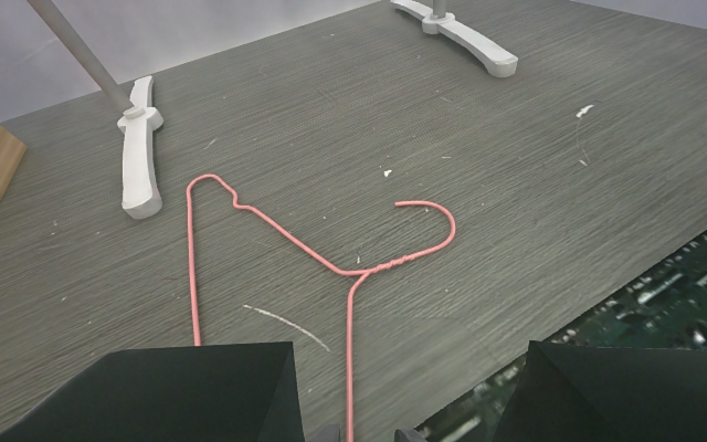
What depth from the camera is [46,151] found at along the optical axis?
0.411 m

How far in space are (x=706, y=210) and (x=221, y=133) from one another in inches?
19.52

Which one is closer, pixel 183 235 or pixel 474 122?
pixel 183 235

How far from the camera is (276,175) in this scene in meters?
0.313

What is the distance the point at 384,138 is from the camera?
0.329 metres

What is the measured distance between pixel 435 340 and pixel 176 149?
38.3cm

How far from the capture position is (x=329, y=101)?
398mm

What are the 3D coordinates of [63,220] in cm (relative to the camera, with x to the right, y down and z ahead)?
(-32.0, -0.1, 31.1)

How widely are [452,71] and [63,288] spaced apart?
20.18 inches

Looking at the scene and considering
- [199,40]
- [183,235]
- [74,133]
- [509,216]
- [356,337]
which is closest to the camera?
[356,337]

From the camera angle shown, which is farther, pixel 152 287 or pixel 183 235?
pixel 183 235

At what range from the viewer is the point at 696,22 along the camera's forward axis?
1.423 feet

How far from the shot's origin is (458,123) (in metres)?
0.329

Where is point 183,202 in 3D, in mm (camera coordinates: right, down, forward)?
(-183, -20, 304)

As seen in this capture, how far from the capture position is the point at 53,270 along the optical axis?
26.8 cm

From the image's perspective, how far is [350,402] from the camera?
0.546ft

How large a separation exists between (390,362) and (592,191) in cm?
22.7

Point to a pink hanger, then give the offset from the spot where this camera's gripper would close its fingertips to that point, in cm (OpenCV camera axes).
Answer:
(349, 367), offset (-0.9, 1.2, 6.3)
